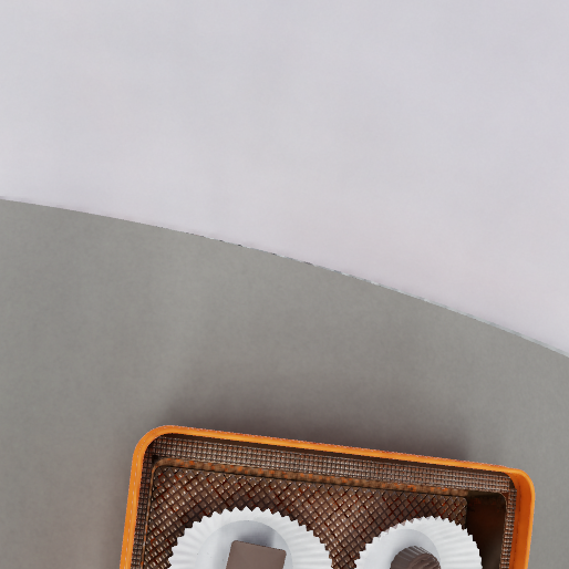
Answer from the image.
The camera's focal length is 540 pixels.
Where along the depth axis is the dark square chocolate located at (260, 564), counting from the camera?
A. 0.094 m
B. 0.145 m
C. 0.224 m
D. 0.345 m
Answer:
C
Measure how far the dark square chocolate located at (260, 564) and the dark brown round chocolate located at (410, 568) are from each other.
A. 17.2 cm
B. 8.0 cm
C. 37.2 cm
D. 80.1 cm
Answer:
B
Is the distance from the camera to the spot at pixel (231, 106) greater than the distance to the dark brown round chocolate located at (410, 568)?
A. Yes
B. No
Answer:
B
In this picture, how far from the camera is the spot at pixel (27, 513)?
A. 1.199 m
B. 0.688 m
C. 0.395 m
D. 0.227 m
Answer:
D
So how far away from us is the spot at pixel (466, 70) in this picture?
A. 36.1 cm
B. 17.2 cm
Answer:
B
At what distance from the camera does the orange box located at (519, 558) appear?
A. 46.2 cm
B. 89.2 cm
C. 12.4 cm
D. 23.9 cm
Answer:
D
